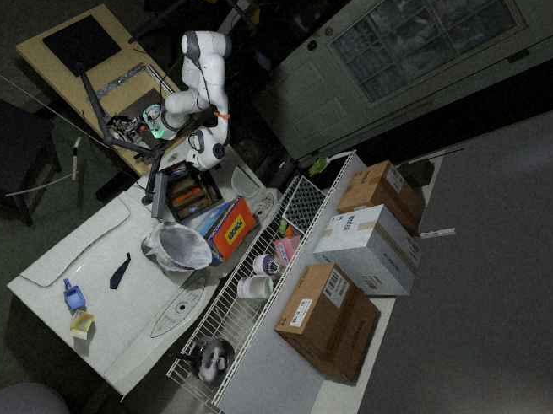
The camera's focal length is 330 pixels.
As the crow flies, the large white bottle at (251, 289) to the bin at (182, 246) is 0.43 m.
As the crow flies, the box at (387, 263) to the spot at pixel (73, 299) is 1.27 m.
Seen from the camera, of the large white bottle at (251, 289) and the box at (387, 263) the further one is the large white bottle.
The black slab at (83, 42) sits 1.67 m from the camera.
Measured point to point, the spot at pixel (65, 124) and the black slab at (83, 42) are 0.85 m apart.
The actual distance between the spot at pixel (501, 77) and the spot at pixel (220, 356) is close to 2.24 m.
